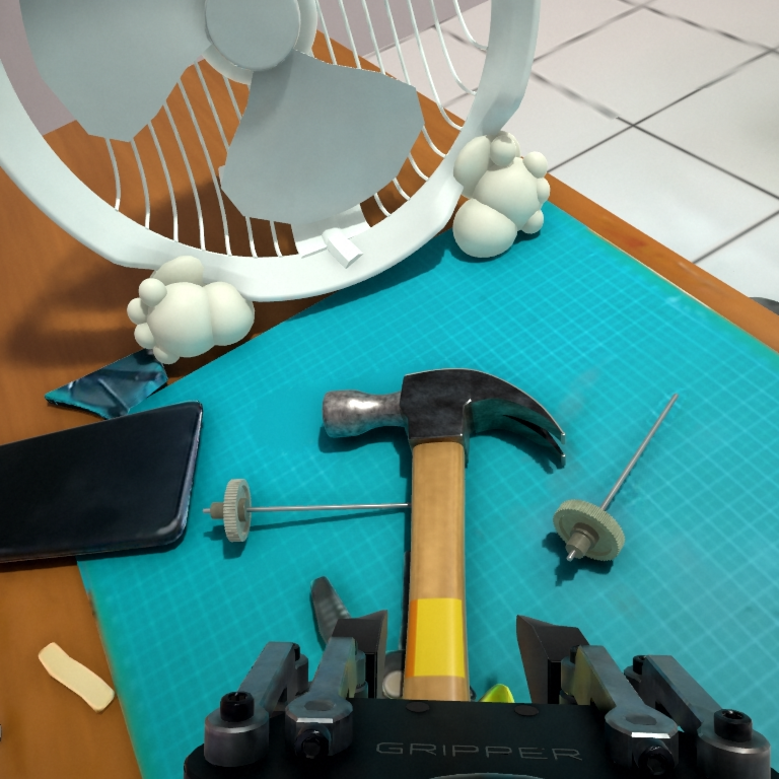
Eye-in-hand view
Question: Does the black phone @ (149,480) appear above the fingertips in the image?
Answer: Yes.

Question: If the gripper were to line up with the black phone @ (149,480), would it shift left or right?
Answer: I'm going with left.

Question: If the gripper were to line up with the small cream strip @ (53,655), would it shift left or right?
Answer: I'm going with left.

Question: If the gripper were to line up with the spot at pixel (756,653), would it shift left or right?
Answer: I'm going with right.

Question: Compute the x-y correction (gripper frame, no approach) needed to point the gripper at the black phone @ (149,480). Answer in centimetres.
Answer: Shift 13.5 cm left and 3.5 cm up.

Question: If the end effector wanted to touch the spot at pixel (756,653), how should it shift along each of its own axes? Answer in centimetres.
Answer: It's 10.2 cm right, 1.3 cm down and 1.3 cm forward in the gripper's frame.

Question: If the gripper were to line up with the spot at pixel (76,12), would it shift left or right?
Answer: I'm going with left.

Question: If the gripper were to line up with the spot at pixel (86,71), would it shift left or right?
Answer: I'm going with left.

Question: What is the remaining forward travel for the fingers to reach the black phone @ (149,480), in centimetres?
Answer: Around 8.8 cm forward.

